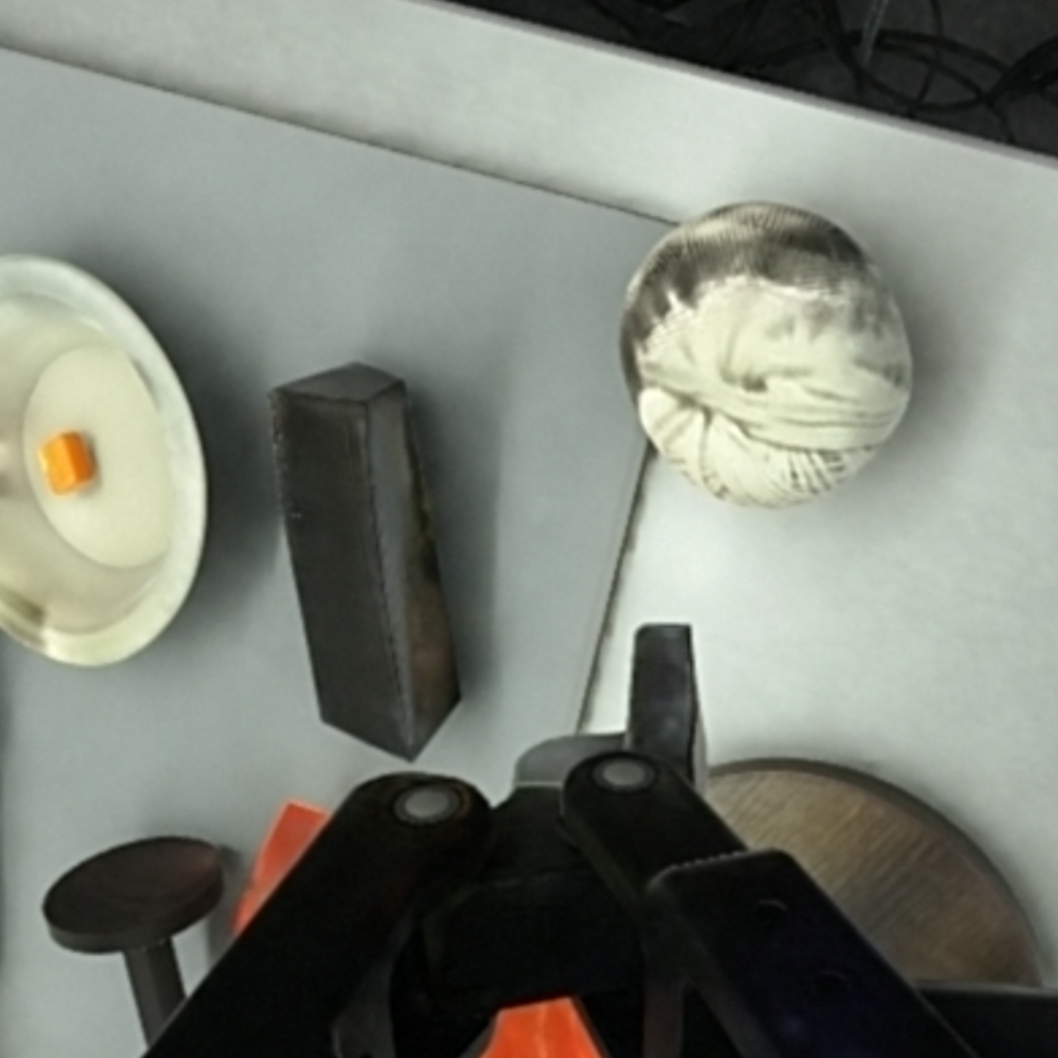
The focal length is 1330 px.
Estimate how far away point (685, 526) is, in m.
0.455
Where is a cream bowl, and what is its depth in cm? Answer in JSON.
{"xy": [1, 504], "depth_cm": 55.6}
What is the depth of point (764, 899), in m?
0.101
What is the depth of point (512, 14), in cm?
119.6
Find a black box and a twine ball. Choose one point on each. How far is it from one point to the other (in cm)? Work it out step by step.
Black box: pixel (385, 621), depth ~ 44.7 cm
Twine ball: pixel (729, 317), depth ~ 36.2 cm
Offset in the image plane ~ 13.5 cm
Depth offset = 44.7 - 36.2 = 8.5 cm
Straight-line distance = sqrt(offset in the image plane**2 + depth offset**2) = sqrt(13.5**2 + 8.5**2) = 16.0 cm
